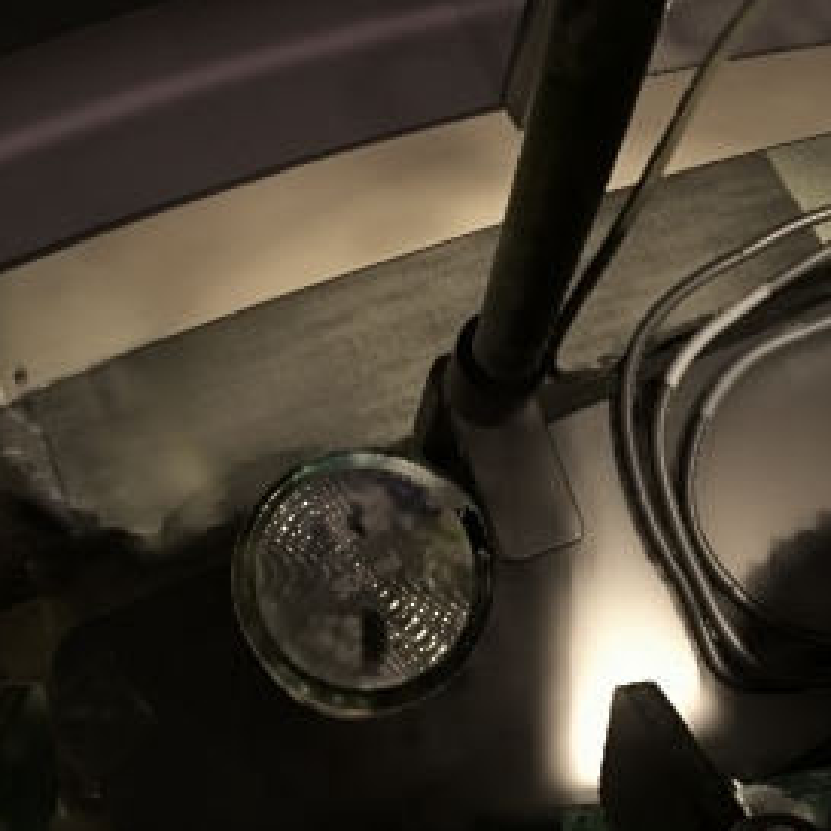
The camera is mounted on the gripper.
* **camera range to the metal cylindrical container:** 21 centimeters
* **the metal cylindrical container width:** 6 centimeters
